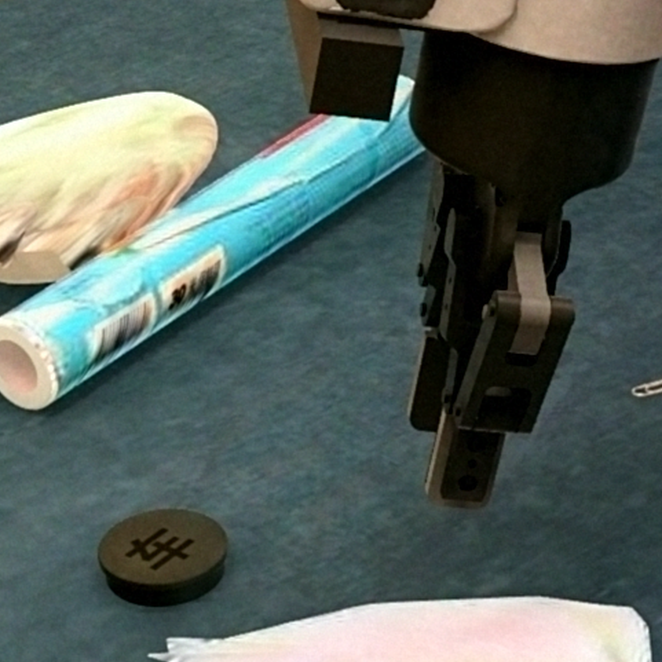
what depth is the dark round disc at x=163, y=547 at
About 0.973 metres
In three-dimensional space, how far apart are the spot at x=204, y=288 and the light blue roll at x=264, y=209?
About 0.055 metres
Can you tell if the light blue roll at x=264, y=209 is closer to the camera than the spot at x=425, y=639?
Nope
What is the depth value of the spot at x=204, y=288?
About 1.151 metres
